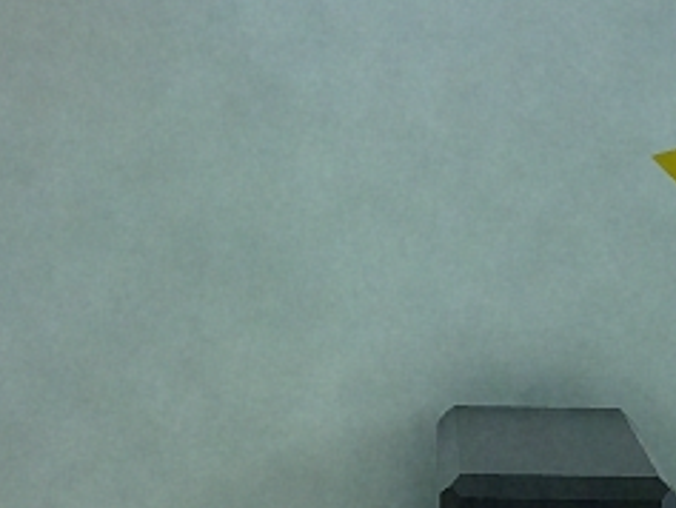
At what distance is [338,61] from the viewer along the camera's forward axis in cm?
11.6

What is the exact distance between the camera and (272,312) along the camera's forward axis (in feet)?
0.386

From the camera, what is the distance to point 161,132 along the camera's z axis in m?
0.117

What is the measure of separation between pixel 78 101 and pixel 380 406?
0.026 m

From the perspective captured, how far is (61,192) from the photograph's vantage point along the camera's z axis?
117 millimetres

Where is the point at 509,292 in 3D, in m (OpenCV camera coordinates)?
(0.010, 0.002, 0.117)

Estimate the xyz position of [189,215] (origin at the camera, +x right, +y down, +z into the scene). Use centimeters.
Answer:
(-0.9, -0.2, 11.7)

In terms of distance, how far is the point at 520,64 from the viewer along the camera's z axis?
0.115m

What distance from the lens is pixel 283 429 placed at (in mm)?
118

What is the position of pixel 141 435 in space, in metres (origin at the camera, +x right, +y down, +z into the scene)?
(-0.012, 0.011, 0.119)

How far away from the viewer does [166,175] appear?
117 millimetres

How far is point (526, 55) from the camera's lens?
11.5 cm

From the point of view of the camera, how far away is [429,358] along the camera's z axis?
0.117 m
